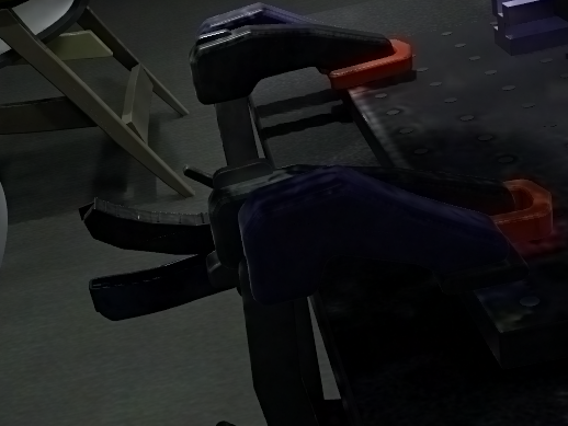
Could you tell me how far apart the surface at (175, 365) and the surface at (250, 124) really are (inches)? 53.0
How much farther off is the surface at (92, 353) than the surface at (250, 124) (inches)? 54.6
Along the viewing direction, how far away is the surface at (138, 245) (inches)? 21.4
does the surface at (156, 358) exceed 30 inches in distance from the camera yes
The surface at (175, 365) closer than the surface at (247, 59)? no
How far from the camera would you say the surface at (234, 38) is (inches)? 19.0
